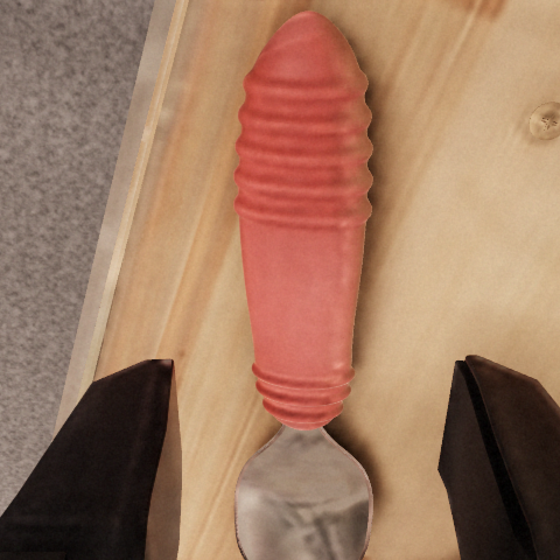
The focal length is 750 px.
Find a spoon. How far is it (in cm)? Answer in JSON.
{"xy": [319, 123], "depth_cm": 12.0}
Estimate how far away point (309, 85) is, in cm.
11.8
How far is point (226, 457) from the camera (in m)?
0.179
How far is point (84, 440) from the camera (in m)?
0.096
